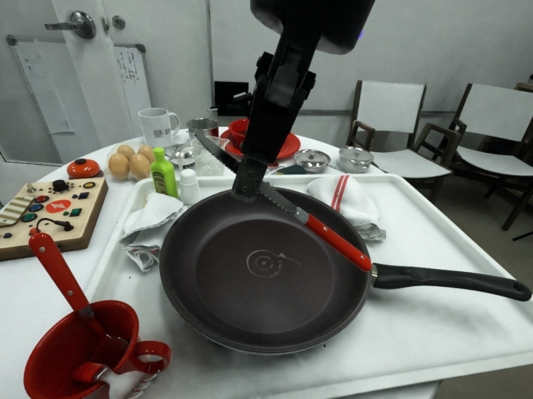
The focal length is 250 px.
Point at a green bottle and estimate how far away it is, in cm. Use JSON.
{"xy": [164, 171], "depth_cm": 49.1}
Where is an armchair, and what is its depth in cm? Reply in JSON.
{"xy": [400, 117], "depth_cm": 166.0}
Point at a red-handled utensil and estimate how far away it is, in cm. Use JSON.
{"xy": [62, 277], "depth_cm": 24.8}
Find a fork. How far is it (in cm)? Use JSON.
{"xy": [94, 373], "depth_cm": 22.2}
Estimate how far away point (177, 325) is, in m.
0.334
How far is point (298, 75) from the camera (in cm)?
14.0
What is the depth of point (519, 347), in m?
0.341
